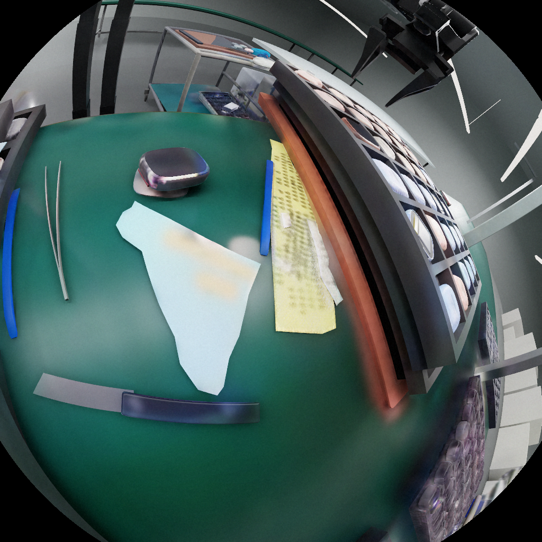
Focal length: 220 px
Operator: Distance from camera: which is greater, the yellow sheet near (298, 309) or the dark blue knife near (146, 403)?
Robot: Probably the yellow sheet.
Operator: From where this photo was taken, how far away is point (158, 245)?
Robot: 146 millimetres from the camera.
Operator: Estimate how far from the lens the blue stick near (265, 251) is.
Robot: About 189 millimetres.
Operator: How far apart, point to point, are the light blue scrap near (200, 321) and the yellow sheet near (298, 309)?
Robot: About 82 millimetres, straight-line.
